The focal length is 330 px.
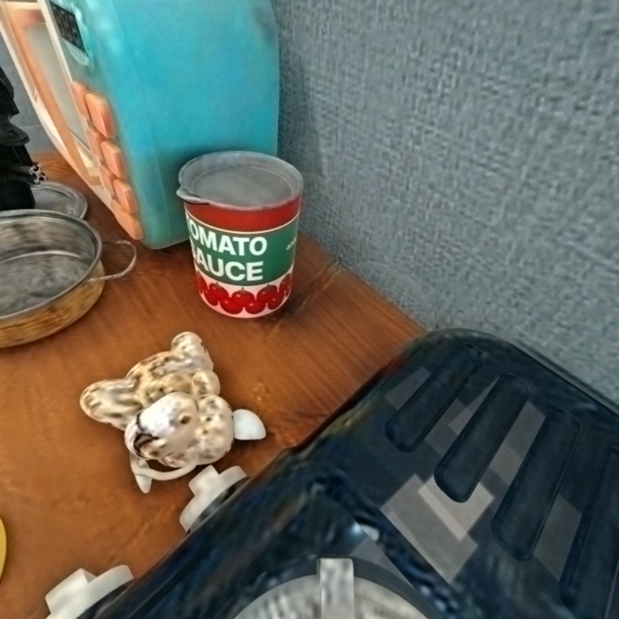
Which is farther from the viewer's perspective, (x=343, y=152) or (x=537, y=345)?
(x=343, y=152)

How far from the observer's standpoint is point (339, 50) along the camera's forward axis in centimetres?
19.9

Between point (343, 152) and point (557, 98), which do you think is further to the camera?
point (343, 152)

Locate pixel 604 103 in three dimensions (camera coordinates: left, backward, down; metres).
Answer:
(-0.113, -0.128, -0.079)

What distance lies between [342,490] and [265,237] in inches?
4.81

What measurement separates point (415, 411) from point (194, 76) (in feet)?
0.635

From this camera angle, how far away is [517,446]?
137mm

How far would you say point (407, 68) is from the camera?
0.573 ft

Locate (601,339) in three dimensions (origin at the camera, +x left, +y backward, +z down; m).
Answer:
(-0.143, -0.163, 0.015)

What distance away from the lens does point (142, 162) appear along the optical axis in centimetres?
17.6

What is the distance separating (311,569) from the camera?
0.103 metres

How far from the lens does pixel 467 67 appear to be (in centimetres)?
15.5

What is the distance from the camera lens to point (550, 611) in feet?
0.336

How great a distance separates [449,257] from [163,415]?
178 mm

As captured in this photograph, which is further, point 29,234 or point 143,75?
point 29,234

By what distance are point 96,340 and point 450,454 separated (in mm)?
195

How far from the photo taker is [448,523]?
115 mm
